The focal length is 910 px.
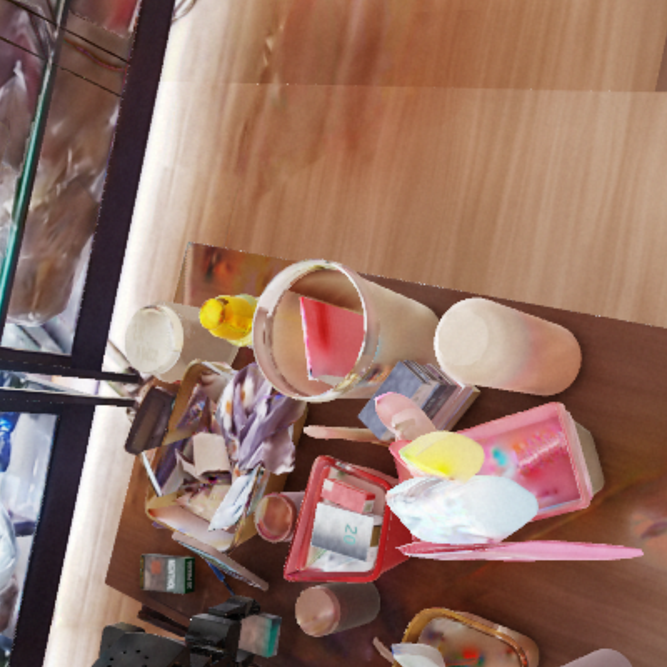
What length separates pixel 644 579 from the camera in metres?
1.041

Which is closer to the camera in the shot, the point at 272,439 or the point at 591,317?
the point at 591,317

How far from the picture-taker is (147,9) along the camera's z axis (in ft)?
7.878

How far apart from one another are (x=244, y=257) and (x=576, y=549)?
29.96 inches

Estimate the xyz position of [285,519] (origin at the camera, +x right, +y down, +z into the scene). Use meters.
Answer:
(-0.063, 0.248, 1.201)

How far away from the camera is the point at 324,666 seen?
4.178 ft

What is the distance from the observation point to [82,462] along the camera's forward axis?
2.459 metres

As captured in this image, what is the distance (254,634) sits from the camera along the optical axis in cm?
124.8

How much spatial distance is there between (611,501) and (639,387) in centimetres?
14.1

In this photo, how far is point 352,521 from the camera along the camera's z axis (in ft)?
3.692

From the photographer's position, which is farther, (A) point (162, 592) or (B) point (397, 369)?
(A) point (162, 592)

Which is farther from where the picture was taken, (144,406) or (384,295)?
(144,406)

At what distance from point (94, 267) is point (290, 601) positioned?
1333mm

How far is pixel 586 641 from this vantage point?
1071mm

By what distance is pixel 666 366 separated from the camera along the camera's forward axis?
3.470 feet

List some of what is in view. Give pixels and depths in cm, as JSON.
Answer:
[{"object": "smartphone", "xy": [222, 561], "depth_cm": 123.6}, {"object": "yellow packet", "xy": [462, 456], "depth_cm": 87.9}]

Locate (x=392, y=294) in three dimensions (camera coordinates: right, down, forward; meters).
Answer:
(0.075, -0.049, 1.143)

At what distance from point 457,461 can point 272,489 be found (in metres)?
0.489
